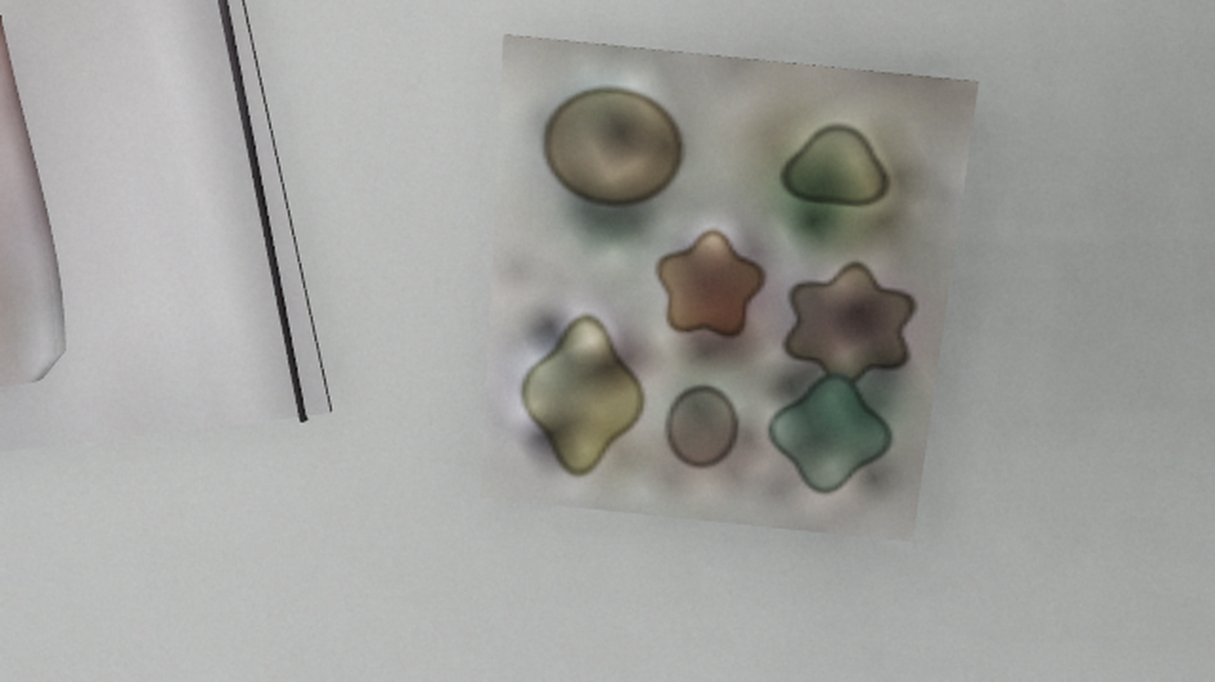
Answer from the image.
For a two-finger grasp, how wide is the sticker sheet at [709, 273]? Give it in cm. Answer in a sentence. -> The width across the sticker sheet works out to 7.1 centimetres.
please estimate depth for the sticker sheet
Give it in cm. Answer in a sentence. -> The sticker sheet lies at roughly 20.9 centimetres from the camera.
